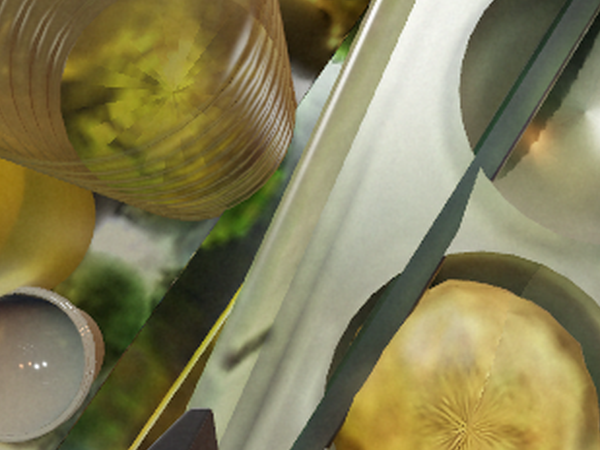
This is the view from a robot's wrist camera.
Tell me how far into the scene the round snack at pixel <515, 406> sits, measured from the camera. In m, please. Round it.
0.16
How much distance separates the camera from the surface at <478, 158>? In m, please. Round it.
0.17
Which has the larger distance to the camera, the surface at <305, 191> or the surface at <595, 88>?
surface at <595, 88>
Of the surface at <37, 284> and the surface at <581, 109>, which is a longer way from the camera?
surface at <37, 284>
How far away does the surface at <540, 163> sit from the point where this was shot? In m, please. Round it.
0.18
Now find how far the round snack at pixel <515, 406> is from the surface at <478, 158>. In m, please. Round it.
0.05
